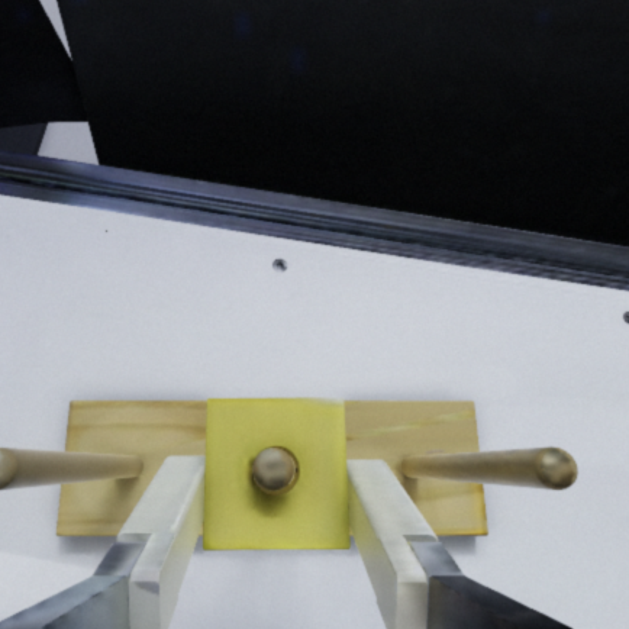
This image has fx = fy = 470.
distance camera to the yellow block at (261, 425): 16.6 cm.
range the spot at pixel (228, 410) to the yellow block at (261, 425): 1.3 cm.
the spot at pixel (229, 277) camera range: 36.4 cm.
closer: the spot at pixel (39, 318) or the spot at pixel (228, 410): The spot at pixel (228, 410).
the spot at pixel (47, 270) vs the spot at pixel (26, 458) closest: The spot at pixel (26, 458).
spatial distance the spot at pixel (39, 318) to the spot at pixel (229, 277): 14.7 cm.
